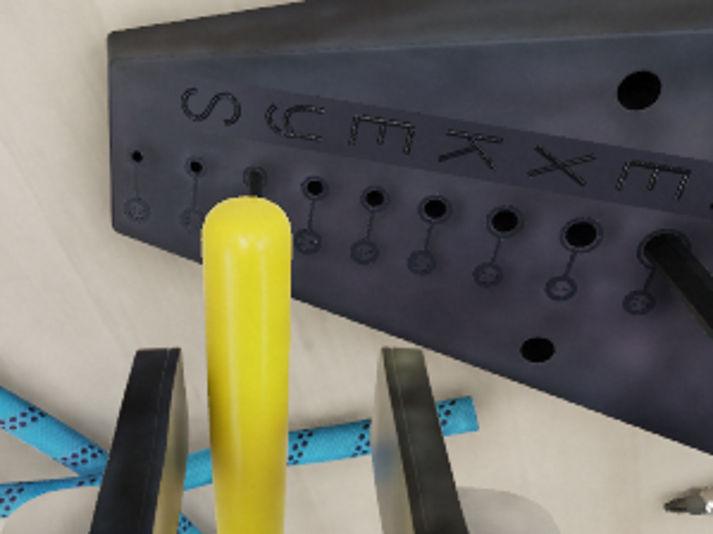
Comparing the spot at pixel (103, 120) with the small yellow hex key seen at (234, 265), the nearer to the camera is the small yellow hex key seen at (234, 265).
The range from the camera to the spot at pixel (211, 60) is 18 cm.
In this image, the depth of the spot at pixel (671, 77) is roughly 17 cm.
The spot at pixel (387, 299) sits 21 cm from the camera.
